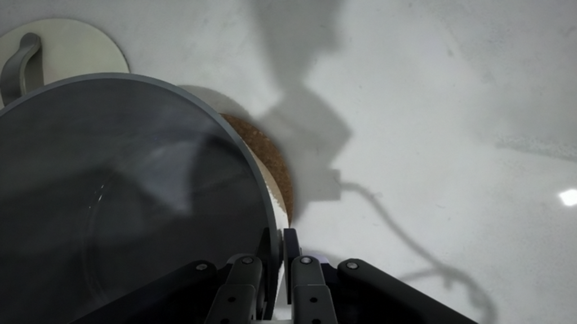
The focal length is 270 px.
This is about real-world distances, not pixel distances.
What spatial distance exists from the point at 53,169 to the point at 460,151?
0.357 m

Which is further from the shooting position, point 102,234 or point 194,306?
point 102,234

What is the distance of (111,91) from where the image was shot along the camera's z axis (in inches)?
6.44

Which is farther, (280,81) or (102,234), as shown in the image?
(280,81)

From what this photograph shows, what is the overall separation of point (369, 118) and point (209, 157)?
0.544ft

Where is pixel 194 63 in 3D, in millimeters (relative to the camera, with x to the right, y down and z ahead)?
(-106, -111, 299)

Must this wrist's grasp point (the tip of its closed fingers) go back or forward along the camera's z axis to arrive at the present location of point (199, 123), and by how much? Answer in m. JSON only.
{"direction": "forward", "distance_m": 0.050}

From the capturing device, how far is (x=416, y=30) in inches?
11.44

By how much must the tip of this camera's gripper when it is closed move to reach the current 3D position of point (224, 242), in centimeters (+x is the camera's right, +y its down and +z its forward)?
(-5.0, 2.2, 7.4)

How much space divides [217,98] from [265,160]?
90mm

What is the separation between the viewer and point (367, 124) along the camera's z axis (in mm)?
277

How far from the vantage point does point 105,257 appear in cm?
23.8

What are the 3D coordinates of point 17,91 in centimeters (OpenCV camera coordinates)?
(-26.8, -6.9, 26.3)

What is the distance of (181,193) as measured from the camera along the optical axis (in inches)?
9.51

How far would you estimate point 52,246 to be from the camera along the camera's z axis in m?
0.213

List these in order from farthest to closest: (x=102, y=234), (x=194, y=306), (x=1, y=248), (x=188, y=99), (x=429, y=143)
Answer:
(x=429, y=143) > (x=102, y=234) > (x=1, y=248) > (x=188, y=99) > (x=194, y=306)

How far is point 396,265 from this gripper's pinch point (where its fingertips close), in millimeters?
154

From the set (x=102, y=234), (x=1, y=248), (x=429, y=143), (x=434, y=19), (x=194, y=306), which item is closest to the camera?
(x=194, y=306)

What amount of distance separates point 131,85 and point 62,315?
18.5 cm

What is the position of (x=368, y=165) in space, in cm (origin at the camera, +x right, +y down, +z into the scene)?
(8.1, 0.4, 27.0)

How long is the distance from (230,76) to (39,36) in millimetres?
232

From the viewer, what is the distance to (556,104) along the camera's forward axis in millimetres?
270

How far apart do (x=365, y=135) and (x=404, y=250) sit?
0.119 m

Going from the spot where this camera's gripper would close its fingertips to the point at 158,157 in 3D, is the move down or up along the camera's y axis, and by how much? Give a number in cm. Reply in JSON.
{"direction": "up", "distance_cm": 5.3}

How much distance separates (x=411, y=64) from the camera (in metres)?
0.285

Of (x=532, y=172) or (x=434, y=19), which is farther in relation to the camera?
(x=434, y=19)

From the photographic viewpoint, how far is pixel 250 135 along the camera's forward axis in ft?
0.892
